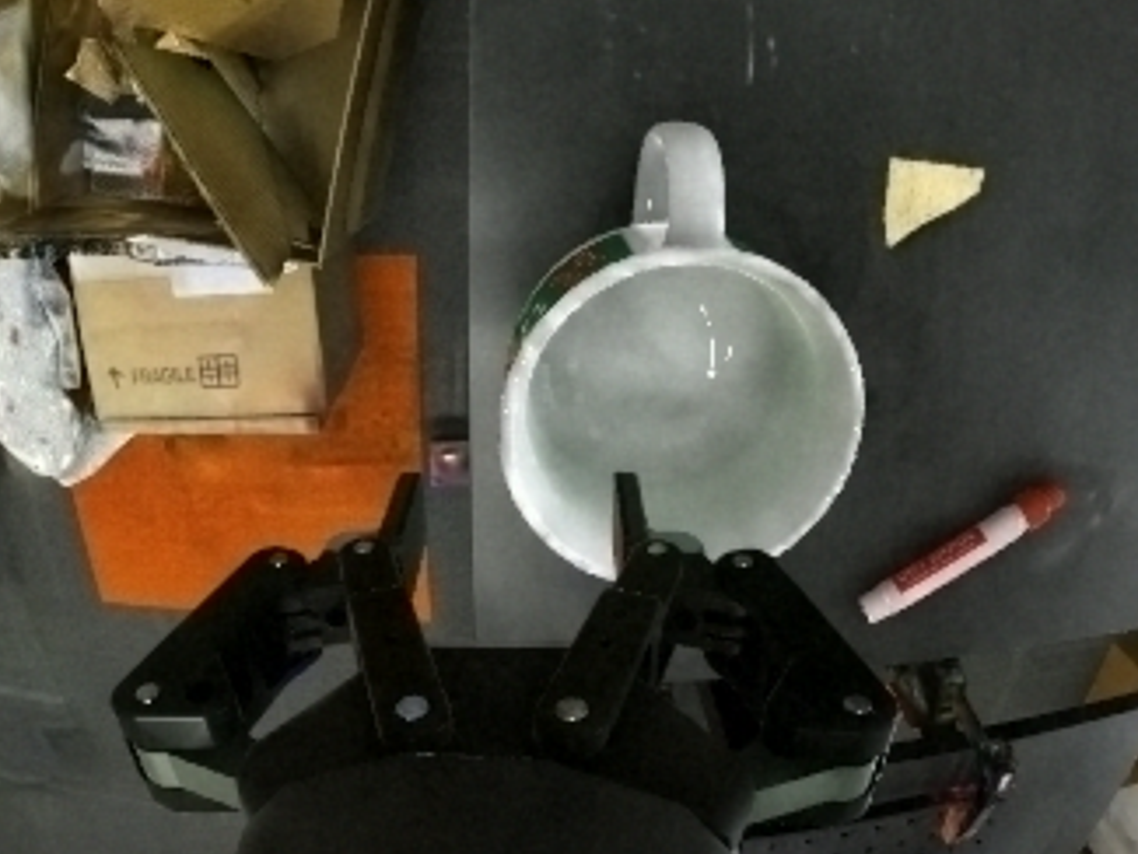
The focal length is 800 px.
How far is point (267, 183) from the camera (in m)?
0.69
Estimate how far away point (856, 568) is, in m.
0.38
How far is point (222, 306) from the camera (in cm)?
82.6
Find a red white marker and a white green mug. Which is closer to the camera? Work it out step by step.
Red white marker: at (936, 575), depth ≈ 36.7 cm
White green mug: at (737, 379), depth ≈ 32.8 cm
Compare the depths: 32.8 < 36.7
Answer: white green mug
